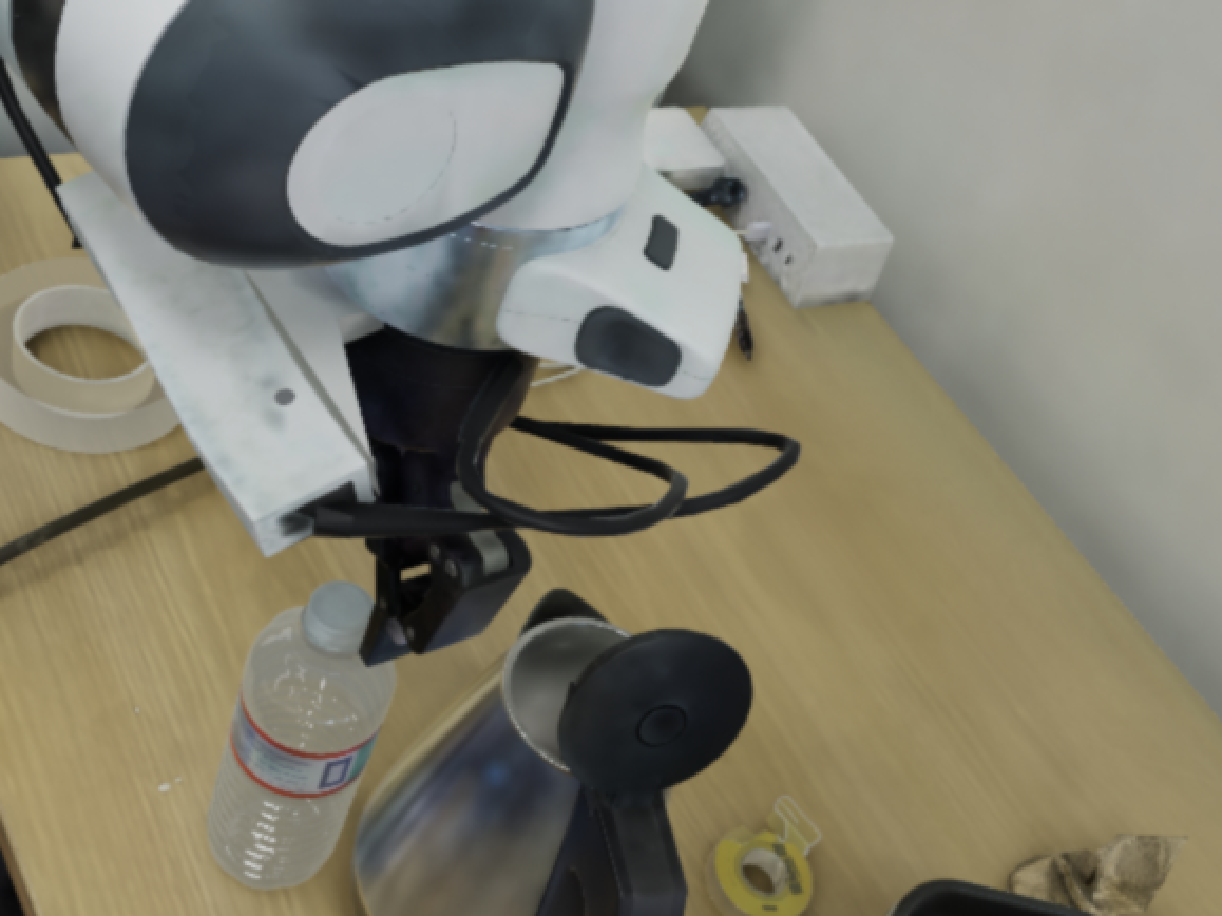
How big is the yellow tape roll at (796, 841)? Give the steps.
True size ≈ 5.4 cm
Edge pixels: (733, 829), (801, 909)
Apparent size = √((801 - 733)² + (909 - 829)²) = 105 px
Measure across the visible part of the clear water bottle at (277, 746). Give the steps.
True size ≈ 6.1 cm
Edge pixels: (229, 728), (360, 778)
Apparent size = √((360 - 229)² + (778 - 728)²) = 140 px
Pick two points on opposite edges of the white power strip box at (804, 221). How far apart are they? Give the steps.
True size ≈ 19.6 cm
Edge pixels: (719, 107), (865, 301)
Apparent size = √((865 - 719)² + (301 - 107)²) = 243 px
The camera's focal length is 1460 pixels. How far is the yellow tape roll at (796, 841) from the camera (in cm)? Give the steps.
Depth = focal length · true size / apparent size = 1460 · 5.4 / 105 = 75.1 cm
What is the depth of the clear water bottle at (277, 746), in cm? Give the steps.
Depth = focal length · true size / apparent size = 1460 · 6.1 / 140 = 63.6 cm
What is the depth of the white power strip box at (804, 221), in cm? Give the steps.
Depth = focal length · true size / apparent size = 1460 · 19.6 / 243 = 117.8 cm
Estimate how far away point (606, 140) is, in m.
0.382
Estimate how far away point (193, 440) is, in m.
0.379
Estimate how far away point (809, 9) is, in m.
1.291
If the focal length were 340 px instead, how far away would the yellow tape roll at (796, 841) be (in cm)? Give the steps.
Depth = focal length · true size / apparent size = 340 · 5.4 / 105 = 17.5 cm
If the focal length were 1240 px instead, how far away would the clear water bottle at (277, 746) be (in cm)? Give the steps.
Depth = focal length · true size / apparent size = 1240 · 6.1 / 140 = 54.0 cm
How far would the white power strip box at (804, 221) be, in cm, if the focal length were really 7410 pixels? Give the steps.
Depth = focal length · true size / apparent size = 7410 · 19.6 / 243 = 597.7 cm
